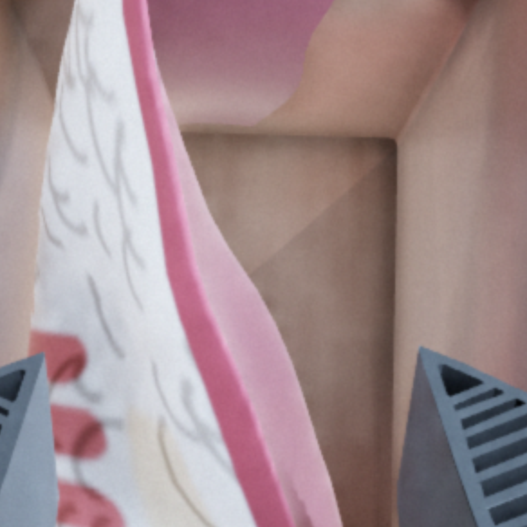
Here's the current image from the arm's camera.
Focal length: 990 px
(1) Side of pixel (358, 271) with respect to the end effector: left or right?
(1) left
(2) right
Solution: 2
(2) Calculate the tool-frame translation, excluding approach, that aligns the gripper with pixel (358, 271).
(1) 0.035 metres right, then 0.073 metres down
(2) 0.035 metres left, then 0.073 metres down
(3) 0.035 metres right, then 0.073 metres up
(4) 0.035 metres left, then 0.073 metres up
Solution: 1
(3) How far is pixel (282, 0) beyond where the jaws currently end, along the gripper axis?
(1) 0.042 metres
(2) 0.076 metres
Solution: 2
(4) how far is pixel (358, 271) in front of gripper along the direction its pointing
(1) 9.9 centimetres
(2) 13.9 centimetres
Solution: 2
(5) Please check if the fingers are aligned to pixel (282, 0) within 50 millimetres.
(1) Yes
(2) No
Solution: 1
